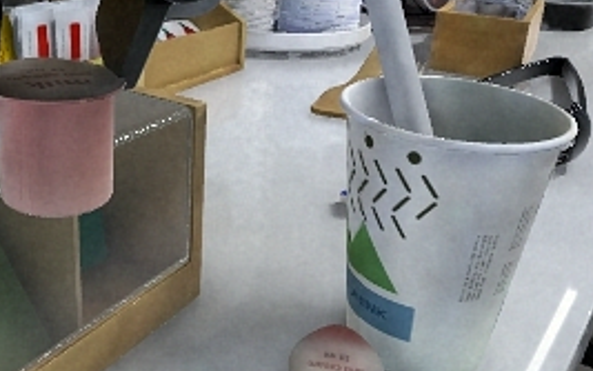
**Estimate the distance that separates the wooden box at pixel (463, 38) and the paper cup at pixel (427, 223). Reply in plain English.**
Best guess: 53.4 cm.

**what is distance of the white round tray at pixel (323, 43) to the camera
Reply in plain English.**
That's 79.7 cm.

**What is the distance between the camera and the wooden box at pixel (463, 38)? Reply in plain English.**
The wooden box at pixel (463, 38) sits about 77.1 cm away.

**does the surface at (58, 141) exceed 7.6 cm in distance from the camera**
yes

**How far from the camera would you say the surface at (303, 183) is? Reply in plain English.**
Roughly 49.0 cm from the viewpoint.

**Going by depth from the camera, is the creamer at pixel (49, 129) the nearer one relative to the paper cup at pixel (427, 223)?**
yes

